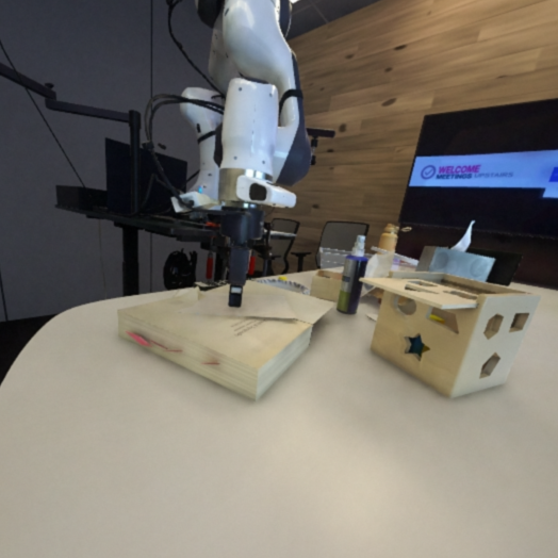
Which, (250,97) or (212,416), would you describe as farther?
(250,97)

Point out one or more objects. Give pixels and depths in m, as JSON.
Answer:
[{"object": "cream pages", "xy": [263, 310], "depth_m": 0.455}, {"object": "thick book", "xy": [249, 342], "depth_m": 0.330}, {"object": "spray bottle", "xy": [349, 299], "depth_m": 0.636}, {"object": "wooden shape sorter box", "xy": [474, 343], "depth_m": 0.342}]

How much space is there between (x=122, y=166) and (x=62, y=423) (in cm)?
105.3

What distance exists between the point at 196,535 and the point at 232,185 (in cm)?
39.5

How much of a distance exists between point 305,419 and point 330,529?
0.104 meters

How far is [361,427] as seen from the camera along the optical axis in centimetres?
27.4

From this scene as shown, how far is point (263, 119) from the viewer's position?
1.288 feet

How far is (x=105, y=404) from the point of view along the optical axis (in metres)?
0.245

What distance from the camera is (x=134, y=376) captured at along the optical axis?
29.4 cm

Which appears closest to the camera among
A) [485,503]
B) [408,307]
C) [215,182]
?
[485,503]

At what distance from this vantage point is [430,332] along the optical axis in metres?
0.380

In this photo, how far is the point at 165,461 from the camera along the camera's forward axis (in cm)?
19.7

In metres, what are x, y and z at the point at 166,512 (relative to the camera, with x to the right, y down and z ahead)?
(-0.077, 0.159, 0.162)

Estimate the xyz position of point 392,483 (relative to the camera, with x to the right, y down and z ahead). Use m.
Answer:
(0.092, 0.171, 0.215)

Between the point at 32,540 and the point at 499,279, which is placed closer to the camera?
the point at 32,540

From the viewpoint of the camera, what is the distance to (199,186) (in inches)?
36.24

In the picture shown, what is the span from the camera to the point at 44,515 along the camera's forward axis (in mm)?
147

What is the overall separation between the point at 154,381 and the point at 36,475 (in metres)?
0.127
